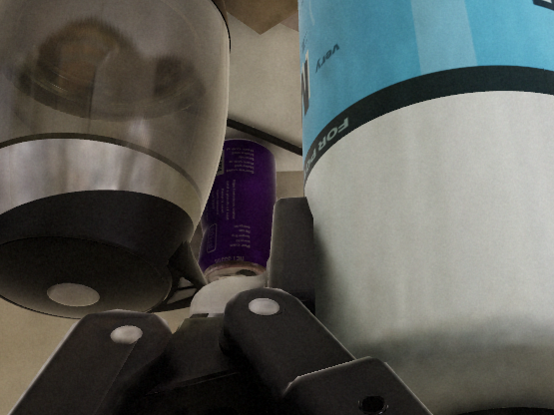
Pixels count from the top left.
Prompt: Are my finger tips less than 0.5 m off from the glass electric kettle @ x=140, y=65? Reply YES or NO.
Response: YES

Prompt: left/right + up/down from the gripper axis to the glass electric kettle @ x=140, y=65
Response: left by 0.114 m; down by 0.051 m

